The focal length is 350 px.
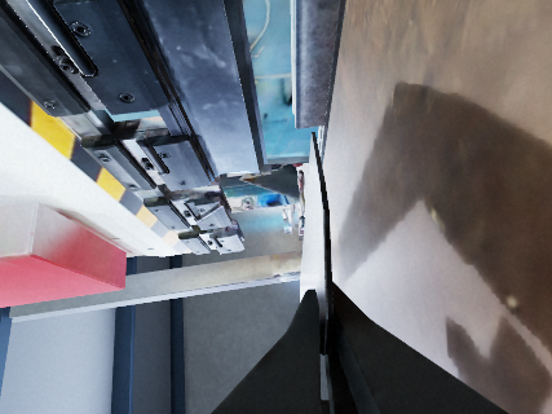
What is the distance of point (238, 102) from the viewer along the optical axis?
18.69 inches

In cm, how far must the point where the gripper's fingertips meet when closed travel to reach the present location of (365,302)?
32.2

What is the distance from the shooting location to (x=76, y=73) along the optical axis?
39.9cm

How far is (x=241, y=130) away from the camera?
53.1 cm

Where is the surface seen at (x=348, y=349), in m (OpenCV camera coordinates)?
(0.015, 0.029, 0.069)

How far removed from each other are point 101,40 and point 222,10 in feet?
0.39

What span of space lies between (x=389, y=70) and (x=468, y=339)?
6.86 inches

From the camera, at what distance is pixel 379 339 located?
6.9 cm

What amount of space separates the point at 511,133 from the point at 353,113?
0.770 ft

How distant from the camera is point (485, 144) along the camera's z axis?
140 mm

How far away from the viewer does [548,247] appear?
11.3 cm

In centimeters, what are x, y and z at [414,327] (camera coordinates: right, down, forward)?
(10.4, 9.0, 25.5)

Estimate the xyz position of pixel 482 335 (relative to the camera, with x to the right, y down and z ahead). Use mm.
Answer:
(99, 62, 162)

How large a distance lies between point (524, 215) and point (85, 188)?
686 millimetres

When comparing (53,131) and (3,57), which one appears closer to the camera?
(3,57)

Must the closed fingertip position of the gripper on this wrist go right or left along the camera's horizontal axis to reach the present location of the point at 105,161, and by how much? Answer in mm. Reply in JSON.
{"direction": "left", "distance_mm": 271}

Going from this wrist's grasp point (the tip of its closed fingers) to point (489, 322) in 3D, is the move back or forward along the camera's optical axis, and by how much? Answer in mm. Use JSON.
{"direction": "forward", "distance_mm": 37}

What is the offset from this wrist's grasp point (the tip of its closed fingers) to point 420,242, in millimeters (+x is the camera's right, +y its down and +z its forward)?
(79, -8, 104)

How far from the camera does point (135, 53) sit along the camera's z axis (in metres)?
0.36

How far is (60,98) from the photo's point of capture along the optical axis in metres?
0.42

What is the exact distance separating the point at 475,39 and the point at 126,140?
481 millimetres

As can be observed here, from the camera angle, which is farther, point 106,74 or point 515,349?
point 106,74

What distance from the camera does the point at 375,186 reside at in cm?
30.6

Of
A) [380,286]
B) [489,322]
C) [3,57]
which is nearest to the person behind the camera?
[489,322]

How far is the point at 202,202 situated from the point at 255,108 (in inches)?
10.55

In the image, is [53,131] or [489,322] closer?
[489,322]

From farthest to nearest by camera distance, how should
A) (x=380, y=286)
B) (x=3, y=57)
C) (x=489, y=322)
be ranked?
(x=3, y=57) → (x=380, y=286) → (x=489, y=322)
